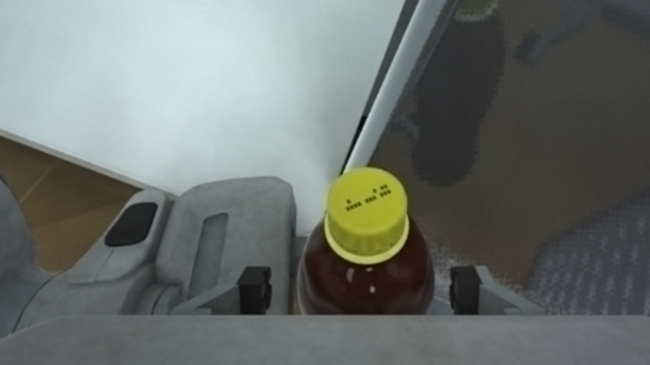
Want to know: the spot at pixel (595, 285) or the spot at pixel (266, 30), nearer the gripper tips?
(A) the spot at pixel (266, 30) (B) the spot at pixel (595, 285)

B

How far would my fingertips travel in a straight line to get to the spot at pixel (232, 211)?
(A) 0.125m (B) 0.239m

A

